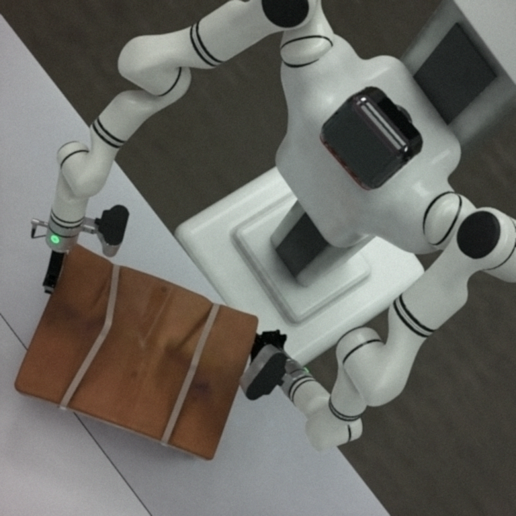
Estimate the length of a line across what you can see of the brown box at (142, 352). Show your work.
Physical span: about 39.1 cm
Edges: (41, 316), (238, 387)
Apparent span = sqrt((238 - 41)^2 + (387 - 316)^2) = 209 px
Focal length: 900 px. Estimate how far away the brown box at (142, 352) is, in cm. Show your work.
Distance from the camera = focal length * physical span / apparent span = 900 * 39.1 / 209 = 168.4 cm
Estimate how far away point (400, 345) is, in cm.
125.7
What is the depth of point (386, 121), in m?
1.148
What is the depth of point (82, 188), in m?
1.435
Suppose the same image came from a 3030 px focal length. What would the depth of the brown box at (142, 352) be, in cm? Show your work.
Distance from the camera = focal length * physical span / apparent span = 3030 * 39.1 / 209 = 566.9 cm
